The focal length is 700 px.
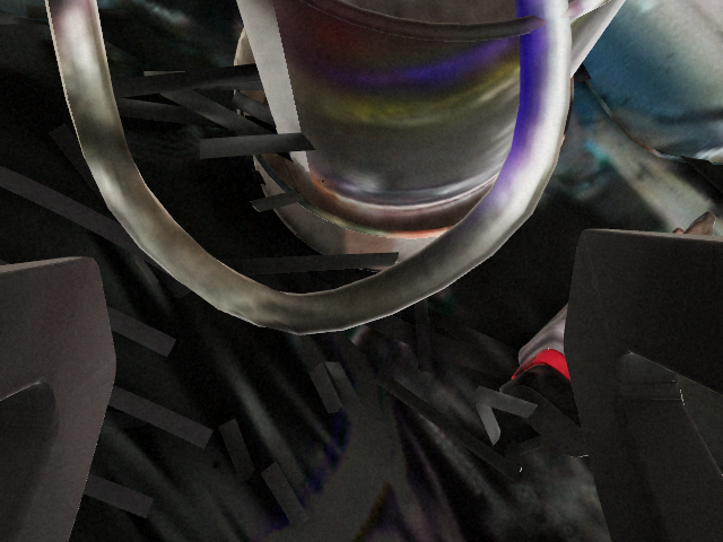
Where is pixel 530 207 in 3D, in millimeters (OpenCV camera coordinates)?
(45, -17, 186)

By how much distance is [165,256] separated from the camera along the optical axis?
21.0 centimetres

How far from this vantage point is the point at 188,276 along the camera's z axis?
0.213 m

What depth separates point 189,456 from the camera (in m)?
0.294

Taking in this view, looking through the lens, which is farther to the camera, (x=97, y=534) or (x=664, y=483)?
(x=97, y=534)

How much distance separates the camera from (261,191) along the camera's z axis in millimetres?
363

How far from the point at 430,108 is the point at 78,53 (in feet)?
0.325

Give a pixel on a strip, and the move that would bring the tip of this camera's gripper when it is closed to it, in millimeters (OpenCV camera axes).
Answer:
(163, 413), offset (-75, 53, 200)

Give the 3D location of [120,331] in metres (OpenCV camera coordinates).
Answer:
(-0.096, 0.024, 0.277)

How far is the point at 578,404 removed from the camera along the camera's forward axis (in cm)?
7.1

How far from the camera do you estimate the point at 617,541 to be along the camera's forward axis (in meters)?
0.061

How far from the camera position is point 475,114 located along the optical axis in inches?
8.40

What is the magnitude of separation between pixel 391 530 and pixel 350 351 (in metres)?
0.083

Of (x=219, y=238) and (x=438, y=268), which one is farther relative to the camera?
(x=219, y=238)

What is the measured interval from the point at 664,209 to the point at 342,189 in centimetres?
18.1

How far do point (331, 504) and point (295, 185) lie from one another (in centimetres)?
15.6

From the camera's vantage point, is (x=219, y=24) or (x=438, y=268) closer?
(x=438, y=268)

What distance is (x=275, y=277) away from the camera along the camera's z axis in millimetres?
338
